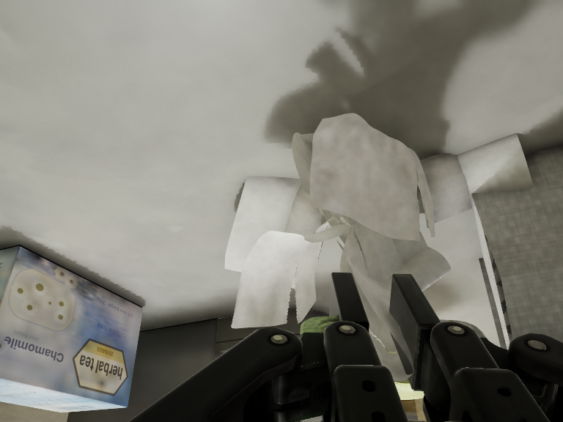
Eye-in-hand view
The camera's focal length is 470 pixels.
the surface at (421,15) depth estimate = 0.156 meters
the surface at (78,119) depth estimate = 0.199 meters
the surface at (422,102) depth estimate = 0.191 meters
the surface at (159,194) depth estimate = 0.249 meters
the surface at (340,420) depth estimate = 0.089 meters
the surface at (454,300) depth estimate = 0.386 meters
